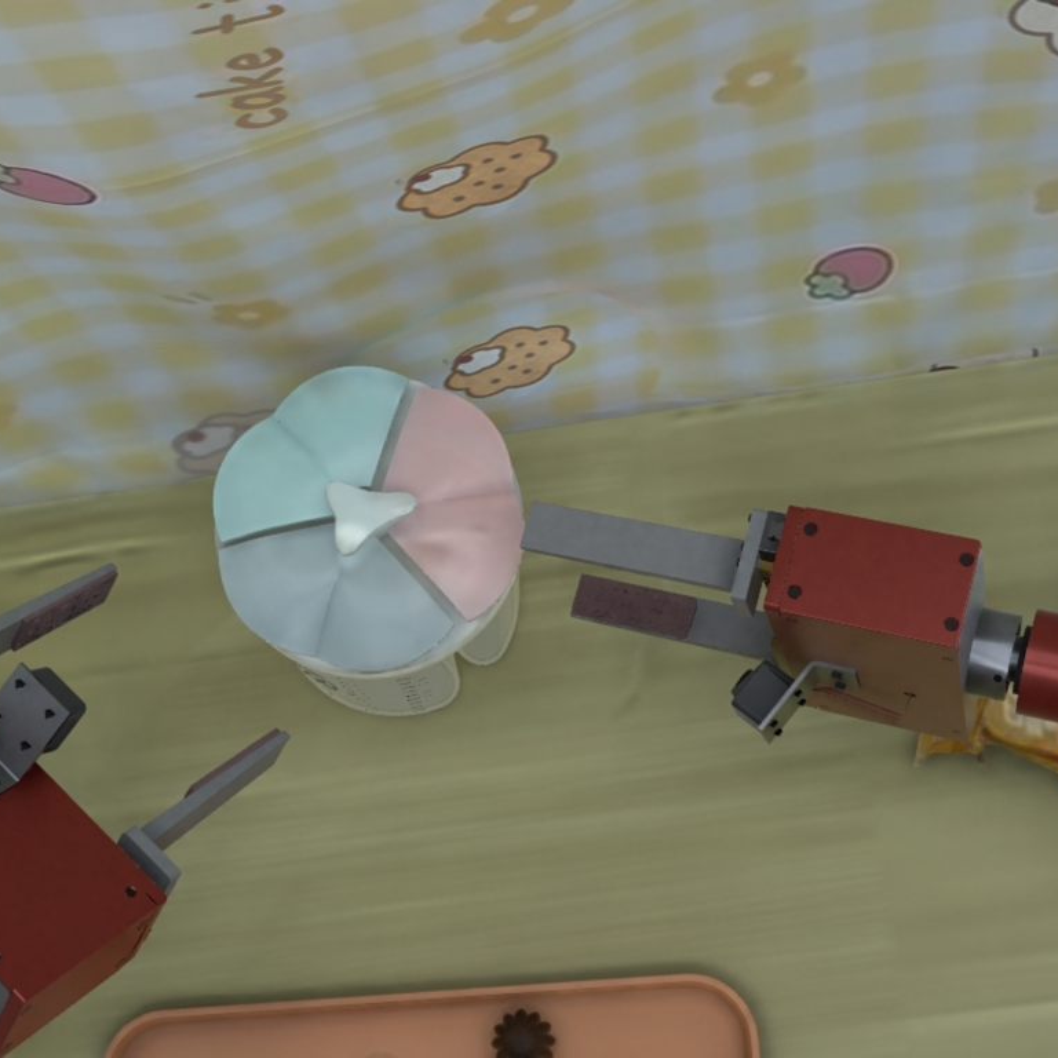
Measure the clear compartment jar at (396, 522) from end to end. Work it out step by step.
Real span ≈ 13.7 cm
Endpoints: (266, 641), (497, 431)
Span in the image = sqrt((497 - 266)^2 + (641 - 431)^2) = 312 px
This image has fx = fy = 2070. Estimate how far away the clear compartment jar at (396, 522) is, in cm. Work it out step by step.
Distance from the camera = focal length * real span / span in the image = 2070 * 13.7 / 312 = 90.9 cm
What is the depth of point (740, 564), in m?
0.801
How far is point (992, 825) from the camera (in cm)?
98.8
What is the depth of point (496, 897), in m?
1.000
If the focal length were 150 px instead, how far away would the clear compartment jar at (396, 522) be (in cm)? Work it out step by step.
Distance from the camera = focal length * real span / span in the image = 150 * 13.7 / 312 = 6.6 cm
